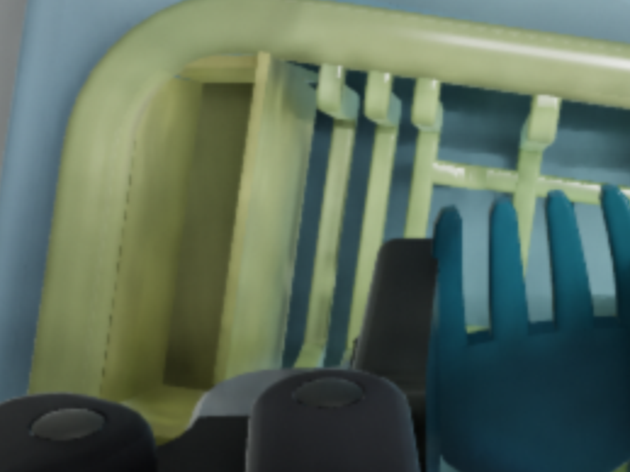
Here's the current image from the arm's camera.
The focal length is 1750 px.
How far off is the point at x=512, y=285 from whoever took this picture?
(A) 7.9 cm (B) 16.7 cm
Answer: B
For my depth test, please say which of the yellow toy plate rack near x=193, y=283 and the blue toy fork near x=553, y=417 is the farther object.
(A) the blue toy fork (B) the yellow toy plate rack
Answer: B
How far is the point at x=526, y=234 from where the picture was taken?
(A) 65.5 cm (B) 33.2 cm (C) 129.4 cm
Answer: B
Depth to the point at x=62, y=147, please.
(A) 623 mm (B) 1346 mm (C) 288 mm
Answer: C
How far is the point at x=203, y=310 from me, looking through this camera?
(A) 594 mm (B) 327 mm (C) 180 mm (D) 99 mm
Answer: B
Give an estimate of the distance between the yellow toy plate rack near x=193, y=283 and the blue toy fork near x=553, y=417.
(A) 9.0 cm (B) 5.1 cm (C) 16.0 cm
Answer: C
